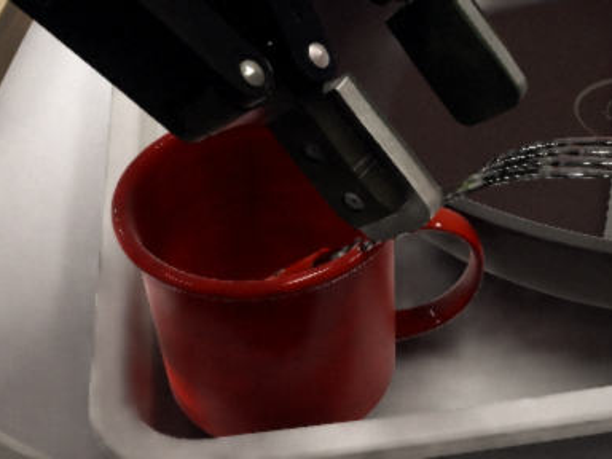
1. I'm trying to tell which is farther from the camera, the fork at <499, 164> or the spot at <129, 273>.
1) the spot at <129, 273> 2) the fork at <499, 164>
1) the spot at <129, 273>
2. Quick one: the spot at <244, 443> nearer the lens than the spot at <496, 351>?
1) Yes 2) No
1) Yes
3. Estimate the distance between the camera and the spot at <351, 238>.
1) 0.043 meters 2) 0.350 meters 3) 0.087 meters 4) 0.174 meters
2) 0.350 meters
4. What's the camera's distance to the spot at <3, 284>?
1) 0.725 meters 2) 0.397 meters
2) 0.397 meters
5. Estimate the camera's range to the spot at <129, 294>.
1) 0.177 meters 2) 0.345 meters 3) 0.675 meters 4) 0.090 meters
2) 0.345 meters
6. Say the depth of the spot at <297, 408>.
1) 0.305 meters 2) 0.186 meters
1) 0.305 meters
